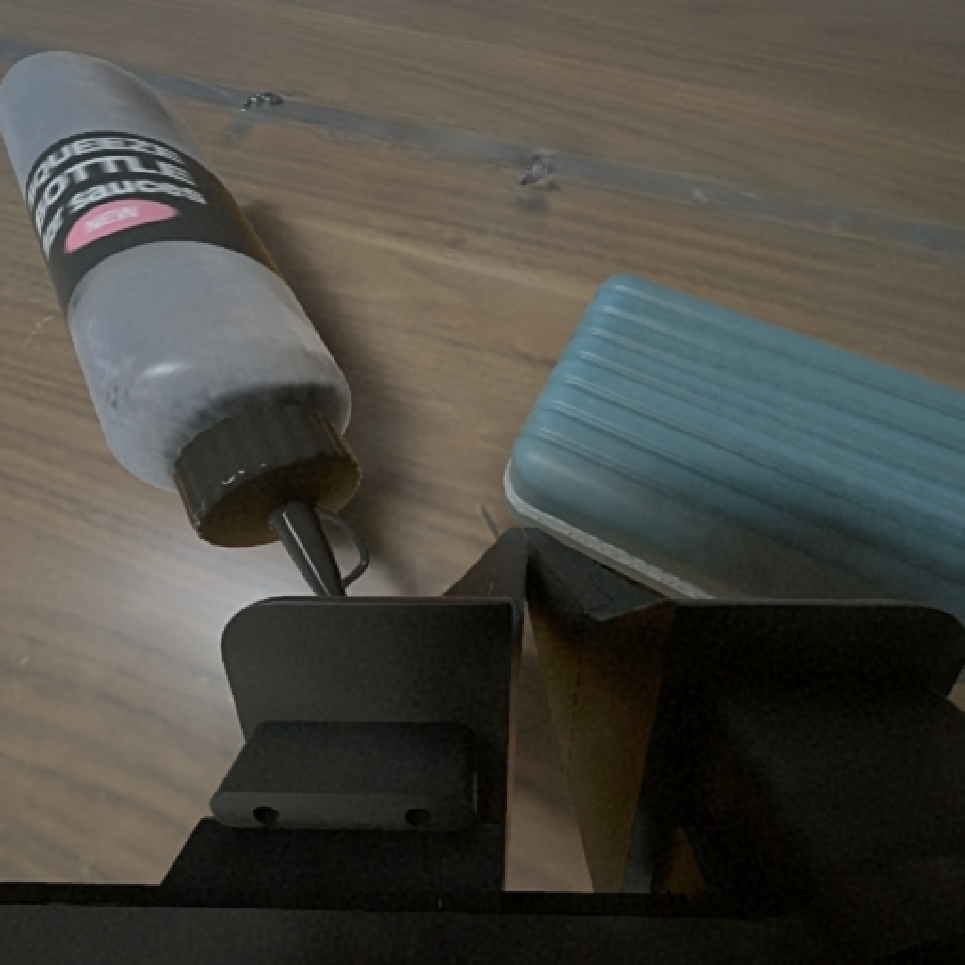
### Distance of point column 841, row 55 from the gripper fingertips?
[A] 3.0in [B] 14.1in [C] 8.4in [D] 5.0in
B

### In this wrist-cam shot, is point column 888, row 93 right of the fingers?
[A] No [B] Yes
B

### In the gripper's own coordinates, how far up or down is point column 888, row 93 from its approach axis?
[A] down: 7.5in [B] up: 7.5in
B

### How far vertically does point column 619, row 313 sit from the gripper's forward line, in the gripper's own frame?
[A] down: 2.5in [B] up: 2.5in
B

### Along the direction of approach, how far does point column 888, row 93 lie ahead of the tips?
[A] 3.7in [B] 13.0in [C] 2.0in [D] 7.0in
D

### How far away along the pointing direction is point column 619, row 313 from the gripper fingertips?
0.6in.

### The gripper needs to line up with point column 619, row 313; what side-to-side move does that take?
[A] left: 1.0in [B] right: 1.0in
B

